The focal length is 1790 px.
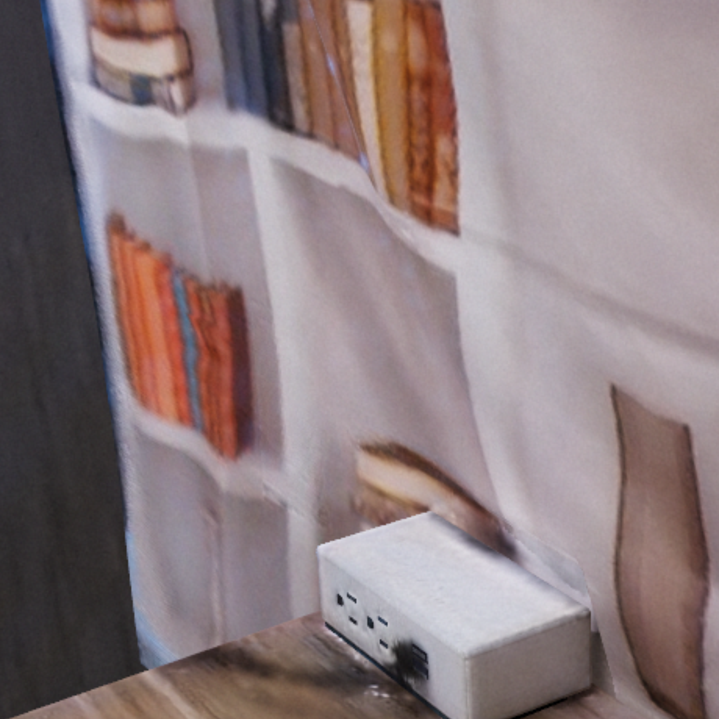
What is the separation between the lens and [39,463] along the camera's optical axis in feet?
7.178

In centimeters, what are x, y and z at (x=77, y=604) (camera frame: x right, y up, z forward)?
(-36.0, -31.2, 227.8)

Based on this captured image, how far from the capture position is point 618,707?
836mm

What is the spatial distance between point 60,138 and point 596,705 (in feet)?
4.547

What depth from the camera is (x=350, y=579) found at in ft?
2.909

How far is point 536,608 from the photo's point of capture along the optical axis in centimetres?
83.7

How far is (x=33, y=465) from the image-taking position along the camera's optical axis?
2.184m

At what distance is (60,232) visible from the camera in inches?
83.21

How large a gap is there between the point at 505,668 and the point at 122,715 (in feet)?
0.627

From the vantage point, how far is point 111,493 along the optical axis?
2.259 meters

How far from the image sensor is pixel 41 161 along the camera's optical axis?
2074 millimetres

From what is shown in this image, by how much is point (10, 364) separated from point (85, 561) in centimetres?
29.4

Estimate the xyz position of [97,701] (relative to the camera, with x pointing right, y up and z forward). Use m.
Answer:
(-0.129, -0.169, 0.879)

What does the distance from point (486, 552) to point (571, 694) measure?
0.089m
